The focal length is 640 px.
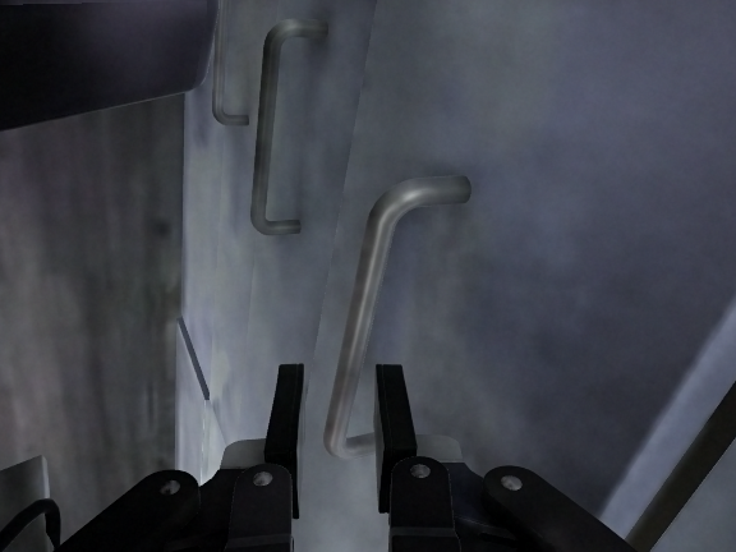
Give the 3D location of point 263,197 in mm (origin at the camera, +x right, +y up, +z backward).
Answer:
(-51, 39, -313)

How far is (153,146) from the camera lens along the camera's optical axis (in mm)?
745

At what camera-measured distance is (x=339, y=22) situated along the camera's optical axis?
0.879 feet

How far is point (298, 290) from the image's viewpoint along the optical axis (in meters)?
0.349

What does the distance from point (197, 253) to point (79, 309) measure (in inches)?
11.36

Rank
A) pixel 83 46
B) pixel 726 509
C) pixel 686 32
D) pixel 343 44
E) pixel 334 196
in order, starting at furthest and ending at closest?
pixel 334 196
pixel 343 44
pixel 726 509
pixel 686 32
pixel 83 46

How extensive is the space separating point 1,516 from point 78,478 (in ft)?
2.877

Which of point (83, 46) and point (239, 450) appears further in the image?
point (239, 450)

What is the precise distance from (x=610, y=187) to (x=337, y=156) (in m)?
0.171

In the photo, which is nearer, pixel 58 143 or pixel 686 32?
pixel 686 32

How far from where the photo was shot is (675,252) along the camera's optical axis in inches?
4.62

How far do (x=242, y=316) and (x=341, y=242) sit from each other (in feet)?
0.938

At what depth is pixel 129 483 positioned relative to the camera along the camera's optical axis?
1070 mm

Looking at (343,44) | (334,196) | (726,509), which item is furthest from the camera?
(334,196)

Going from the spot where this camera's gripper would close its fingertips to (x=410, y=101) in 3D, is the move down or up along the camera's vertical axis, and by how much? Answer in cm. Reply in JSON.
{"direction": "up", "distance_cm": 8.4}

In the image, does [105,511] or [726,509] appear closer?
[105,511]

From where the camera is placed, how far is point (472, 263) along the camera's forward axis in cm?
17.1

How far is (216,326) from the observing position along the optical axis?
1.948ft

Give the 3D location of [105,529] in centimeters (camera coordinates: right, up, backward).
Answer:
(-4.9, -4.8, -11.9)

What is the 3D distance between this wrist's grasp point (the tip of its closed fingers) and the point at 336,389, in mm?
16

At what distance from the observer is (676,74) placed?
0.371 feet

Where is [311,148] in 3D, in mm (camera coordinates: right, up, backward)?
(-28, 62, -310)

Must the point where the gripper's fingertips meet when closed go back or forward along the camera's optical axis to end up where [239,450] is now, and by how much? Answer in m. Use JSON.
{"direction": "back", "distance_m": 0.032}

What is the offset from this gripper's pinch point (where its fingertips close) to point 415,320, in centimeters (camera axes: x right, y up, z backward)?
(2.3, 1.9, -2.0)

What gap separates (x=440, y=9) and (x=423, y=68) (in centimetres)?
1.6

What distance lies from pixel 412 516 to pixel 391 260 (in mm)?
101

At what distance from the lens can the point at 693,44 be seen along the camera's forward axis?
0.110 m
